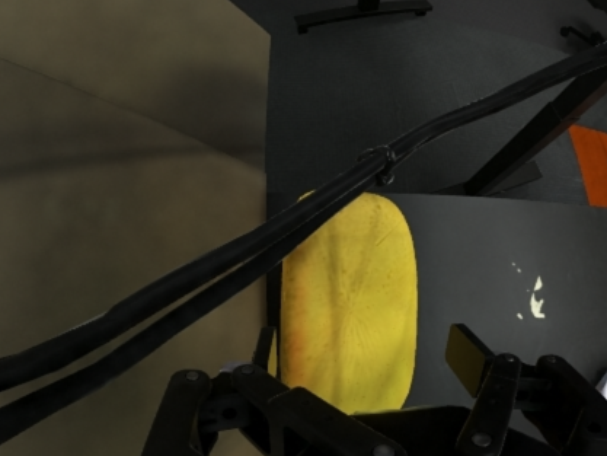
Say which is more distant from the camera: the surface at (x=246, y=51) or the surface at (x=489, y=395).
the surface at (x=246, y=51)
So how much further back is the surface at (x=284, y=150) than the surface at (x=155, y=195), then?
around 0.945 m
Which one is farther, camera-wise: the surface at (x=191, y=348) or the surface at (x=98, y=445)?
the surface at (x=191, y=348)
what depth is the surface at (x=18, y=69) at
around 0.098 m
